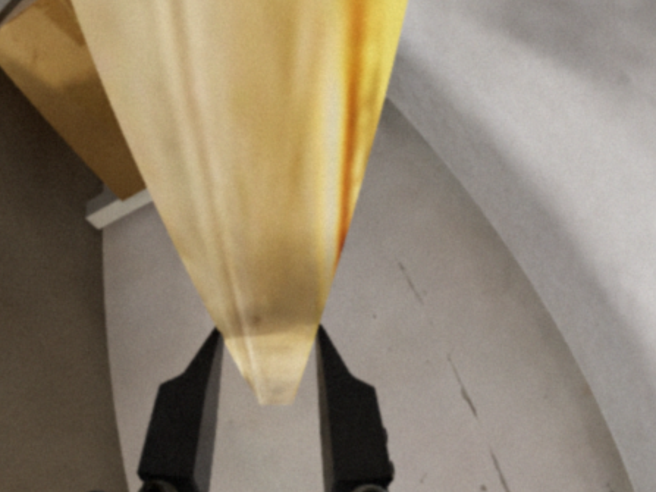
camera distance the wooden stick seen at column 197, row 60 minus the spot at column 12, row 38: -31.5cm.
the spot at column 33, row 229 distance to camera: 48.8cm.
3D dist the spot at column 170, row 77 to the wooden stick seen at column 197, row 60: 0.4cm.
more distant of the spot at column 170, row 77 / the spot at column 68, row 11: The spot at column 68, row 11.
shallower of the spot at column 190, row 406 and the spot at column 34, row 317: The spot at column 190, row 406.
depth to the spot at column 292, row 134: 4.5cm.
